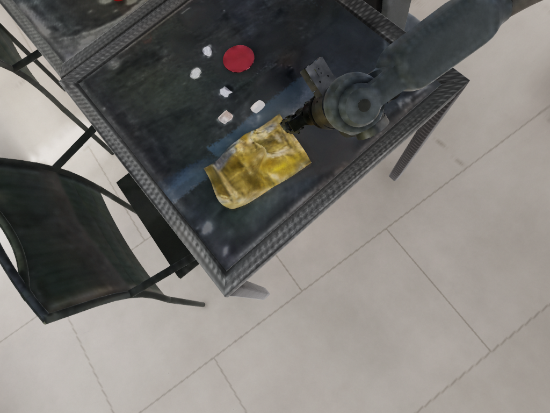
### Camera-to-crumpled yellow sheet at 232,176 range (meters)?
0.863m.

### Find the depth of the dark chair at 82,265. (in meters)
0.864m.

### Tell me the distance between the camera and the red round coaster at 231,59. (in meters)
0.973m.

